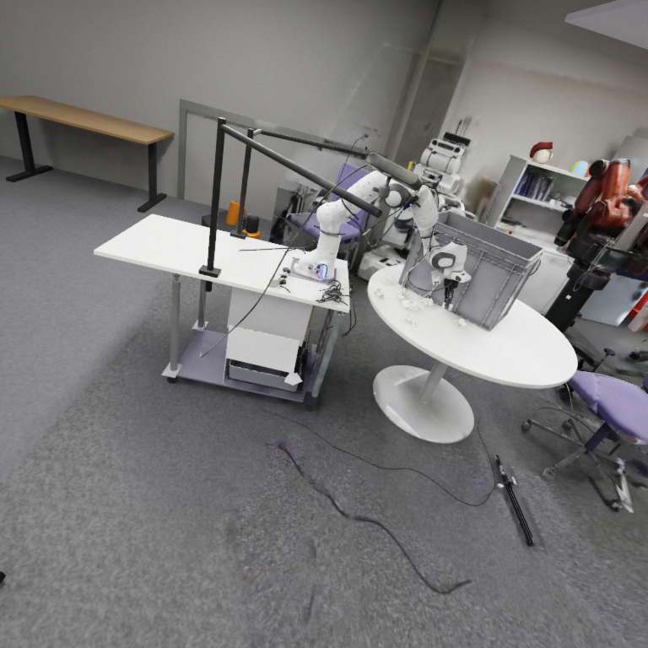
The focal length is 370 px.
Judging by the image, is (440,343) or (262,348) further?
(262,348)

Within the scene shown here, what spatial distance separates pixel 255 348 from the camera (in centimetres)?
199.9

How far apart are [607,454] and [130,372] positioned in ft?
9.713

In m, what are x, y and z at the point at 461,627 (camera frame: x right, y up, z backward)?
(0.541, -1.198, -1.466)

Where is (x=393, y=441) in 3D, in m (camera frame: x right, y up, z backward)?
(0.408, -0.690, -2.178)

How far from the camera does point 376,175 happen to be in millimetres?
1623

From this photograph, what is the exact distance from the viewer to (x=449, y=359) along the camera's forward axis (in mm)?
1683

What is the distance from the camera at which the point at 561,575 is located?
174.7cm

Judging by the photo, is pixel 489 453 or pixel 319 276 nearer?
pixel 319 276

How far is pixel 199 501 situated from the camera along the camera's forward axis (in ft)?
5.325

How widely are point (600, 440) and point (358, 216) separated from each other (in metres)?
2.450

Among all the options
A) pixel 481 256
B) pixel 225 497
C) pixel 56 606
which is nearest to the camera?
pixel 56 606

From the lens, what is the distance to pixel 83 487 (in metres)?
1.556

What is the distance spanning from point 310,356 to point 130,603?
5.138 ft

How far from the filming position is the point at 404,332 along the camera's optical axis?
1.785 m

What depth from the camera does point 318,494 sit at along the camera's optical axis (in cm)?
178.9

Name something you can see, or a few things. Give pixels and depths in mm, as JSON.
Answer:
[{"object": "purple chair", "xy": [617, 403], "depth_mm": 2054}]

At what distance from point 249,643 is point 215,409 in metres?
1.058
